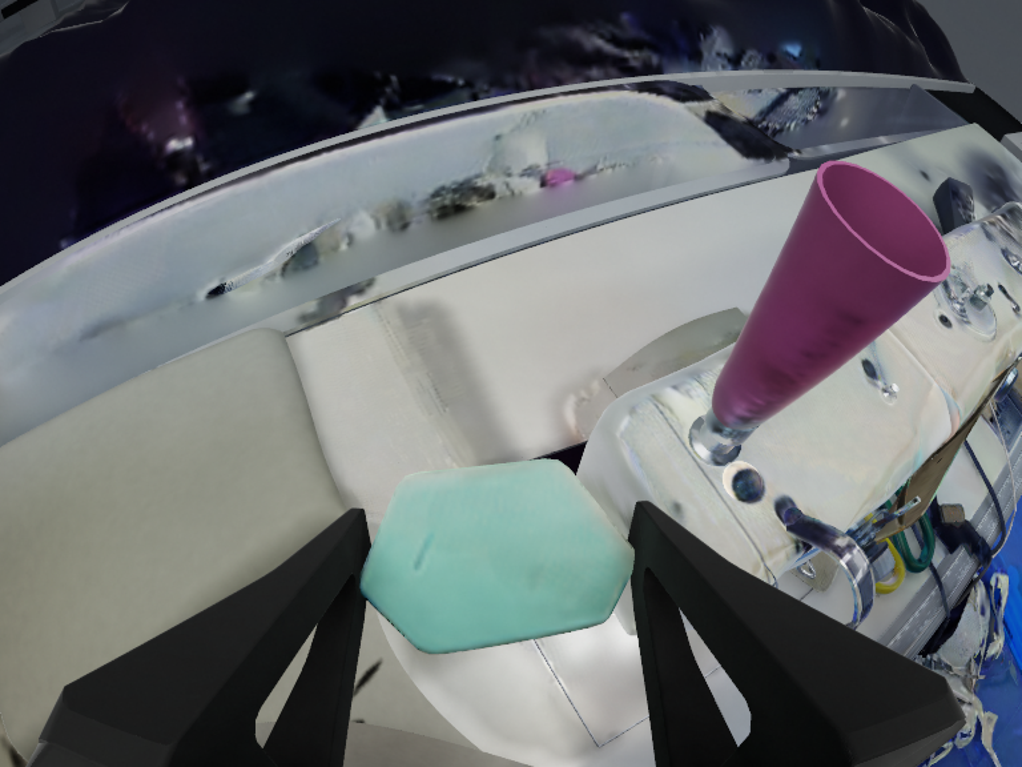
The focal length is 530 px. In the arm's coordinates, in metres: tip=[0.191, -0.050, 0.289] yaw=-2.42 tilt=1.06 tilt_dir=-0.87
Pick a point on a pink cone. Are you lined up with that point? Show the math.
Pink cone: pixel (821, 277)
Going straight down, the gripper lands at: (486, 637)
Offset right in the picture: about 0.064 m
Offset up in the picture: about 0.035 m
Picture right, in the arm's axes = (cos(yaw), sin(yaw)) = (cos(-2.42), sin(-2.42)) = (-0.751, -0.661)
Picture up, in the arm's axes = (-sin(yaw), cos(yaw)) = (0.661, -0.751)
Move = offset right * picture right + offset up * picture up = 0.064 * (-0.751, -0.661) + 0.035 * (0.661, -0.751) = (-0.025, -0.069) m
Goal = tip + move = (0.191, -0.050) + (-0.025, -0.069) = (0.166, -0.119) m
Length of the move = sqrt((-0.025)^2 + (-0.069)^2) = 0.073 m
Lined up (within 0.02 m)? 0.073 >= 0.02, so no
